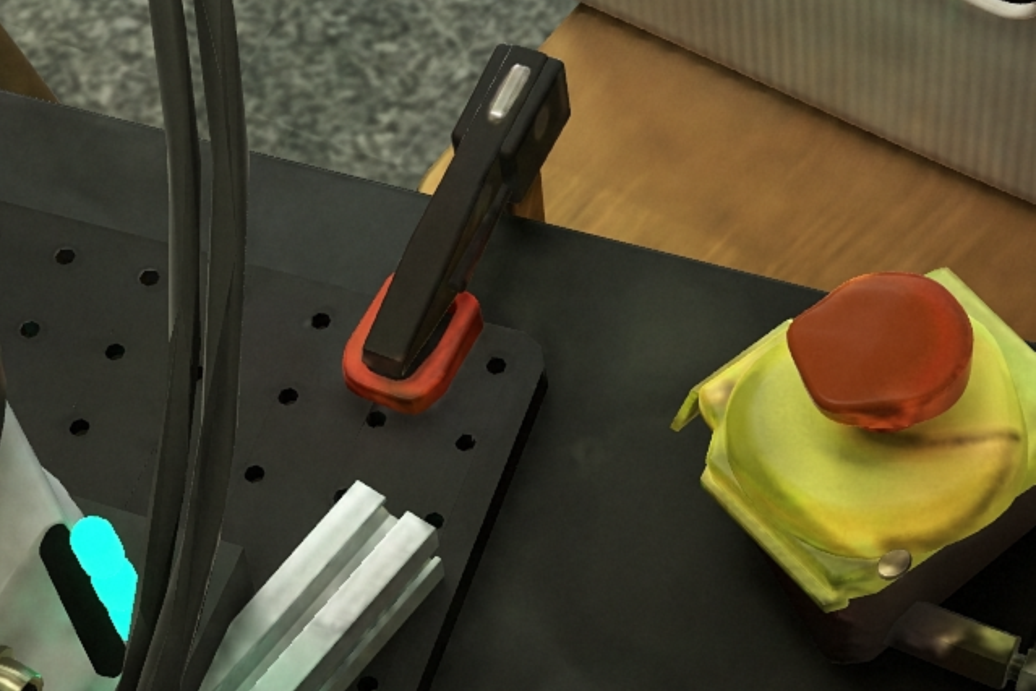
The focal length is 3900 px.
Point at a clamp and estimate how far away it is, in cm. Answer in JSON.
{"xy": [509, 130], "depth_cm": 105.6}
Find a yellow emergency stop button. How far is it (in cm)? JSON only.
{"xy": [887, 513], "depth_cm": 94.8}
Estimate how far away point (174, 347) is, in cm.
66.3
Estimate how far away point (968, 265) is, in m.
1.194
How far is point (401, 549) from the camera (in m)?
0.989
